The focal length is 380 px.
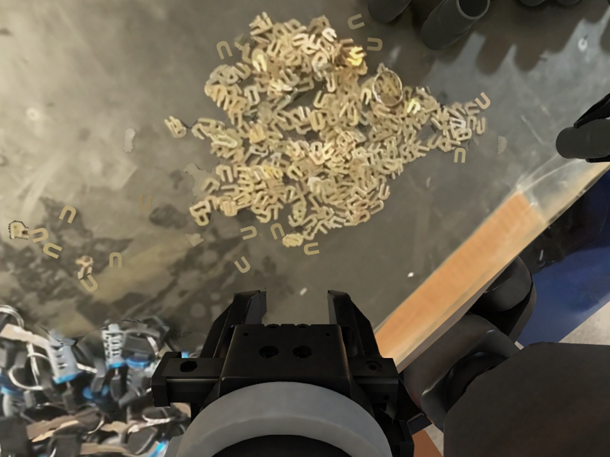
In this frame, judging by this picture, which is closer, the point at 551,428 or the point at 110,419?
the point at 551,428

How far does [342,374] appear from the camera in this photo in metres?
0.103

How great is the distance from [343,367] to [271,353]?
2.2 centimetres

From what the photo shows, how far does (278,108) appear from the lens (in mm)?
257

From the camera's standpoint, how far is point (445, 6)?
0.775 ft

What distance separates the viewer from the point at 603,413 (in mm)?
219

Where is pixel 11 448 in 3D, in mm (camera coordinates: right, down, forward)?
(-192, 144, 245)

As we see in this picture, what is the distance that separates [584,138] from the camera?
0.250 m

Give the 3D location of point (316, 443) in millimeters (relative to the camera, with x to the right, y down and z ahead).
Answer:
(3, 52, 91)

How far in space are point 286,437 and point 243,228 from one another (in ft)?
0.628

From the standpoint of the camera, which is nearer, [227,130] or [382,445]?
[382,445]

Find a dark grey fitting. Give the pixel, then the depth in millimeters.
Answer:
(607, 132), 236 millimeters

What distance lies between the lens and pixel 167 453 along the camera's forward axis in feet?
0.330

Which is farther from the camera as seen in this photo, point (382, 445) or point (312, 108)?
point (312, 108)

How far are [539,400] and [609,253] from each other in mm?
905

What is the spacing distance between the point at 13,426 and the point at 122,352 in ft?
0.258

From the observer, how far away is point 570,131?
263mm

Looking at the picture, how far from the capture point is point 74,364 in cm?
24.9
